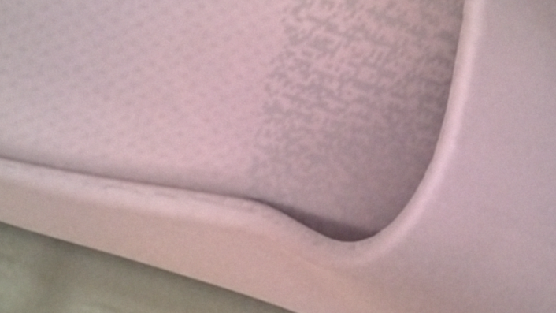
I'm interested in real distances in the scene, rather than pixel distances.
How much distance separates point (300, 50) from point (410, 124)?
0.086 ft

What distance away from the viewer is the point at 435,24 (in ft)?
1.523

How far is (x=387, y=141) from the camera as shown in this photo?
0.460 metres

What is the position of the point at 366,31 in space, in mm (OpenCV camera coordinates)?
(17, -25, 463)

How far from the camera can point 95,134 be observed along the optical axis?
0.458 m

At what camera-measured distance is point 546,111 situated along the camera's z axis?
405 mm

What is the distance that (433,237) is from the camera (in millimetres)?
403

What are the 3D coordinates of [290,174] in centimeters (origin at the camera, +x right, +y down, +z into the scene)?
(0.3, 0.4, 45.5)

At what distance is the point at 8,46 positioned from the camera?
0.461m

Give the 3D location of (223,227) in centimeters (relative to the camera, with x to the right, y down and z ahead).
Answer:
(-1.0, 1.4, 44.7)

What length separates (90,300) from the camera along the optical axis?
481 millimetres

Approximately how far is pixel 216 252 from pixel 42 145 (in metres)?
0.040

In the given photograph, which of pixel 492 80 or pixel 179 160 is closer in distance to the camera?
pixel 492 80

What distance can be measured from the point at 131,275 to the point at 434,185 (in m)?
0.102

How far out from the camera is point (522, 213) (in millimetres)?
404

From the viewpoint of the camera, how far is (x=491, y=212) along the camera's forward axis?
403 mm

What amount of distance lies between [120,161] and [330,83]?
0.144ft

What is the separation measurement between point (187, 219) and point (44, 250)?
0.148 ft

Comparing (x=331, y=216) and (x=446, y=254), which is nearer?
(x=446, y=254)

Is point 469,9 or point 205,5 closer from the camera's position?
point 469,9
